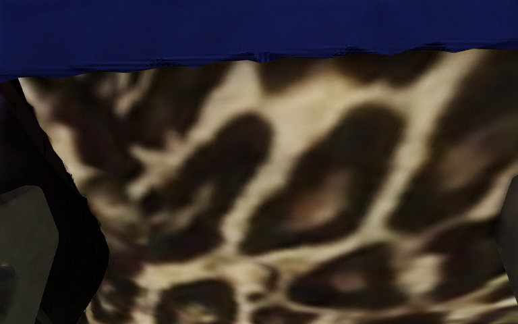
**With a tolerance of 4 centimetres, is the gripper pointed at pixel [8, 89]? Answer in JSON.**
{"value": false}

**Are you pointing at pixel [202, 73] closely enough that the miss is under 4 centimetres? Answer in JSON.**
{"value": true}

**Relative to where the hand is now, is pixel [212, 73] left or right? Answer in JSON.**
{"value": "left"}

**How far forward of the tool tip is pixel [202, 73], along the tool axis? I need it in cm. Answer in JSON.**
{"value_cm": 0.7}

**what is distance of pixel [212, 73] to the camera
I need it in cm. Answer in JSON.**
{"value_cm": 7.2}

